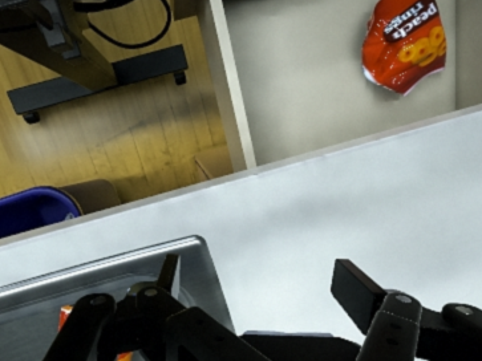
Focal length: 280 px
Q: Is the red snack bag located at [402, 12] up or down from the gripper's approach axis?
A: It's up in the gripper's frame.
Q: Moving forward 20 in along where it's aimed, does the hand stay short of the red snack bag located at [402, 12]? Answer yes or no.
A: no
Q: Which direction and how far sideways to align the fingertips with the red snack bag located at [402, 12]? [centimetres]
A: I'd say 23.0 cm to the right.
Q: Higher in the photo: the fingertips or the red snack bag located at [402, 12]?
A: The red snack bag located at [402, 12] is higher in the photo.
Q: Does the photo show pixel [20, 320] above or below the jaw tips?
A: In the photo, pixel [20, 320] is below the jaw tips.
